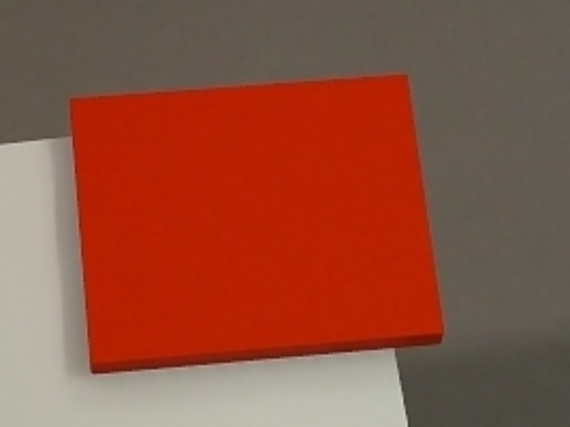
Input: Estimate, in the real 3D scene, the distance from pixel (x=376, y=99) to pixel (x=146, y=229). I need it in centimetres. Answer in JSON.
Output: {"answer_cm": 11.9}
Input: How far away does pixel (x=231, y=212) sit from the point where this was shot? I need it in centimetres. Answer in JSON.
Output: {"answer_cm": 102.7}
Input: Please compute the straight-line distance between pixel (x=432, y=278) and pixel (x=402, y=272). I need it in centimetres. Answer in JSON.
Output: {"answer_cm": 1.3}
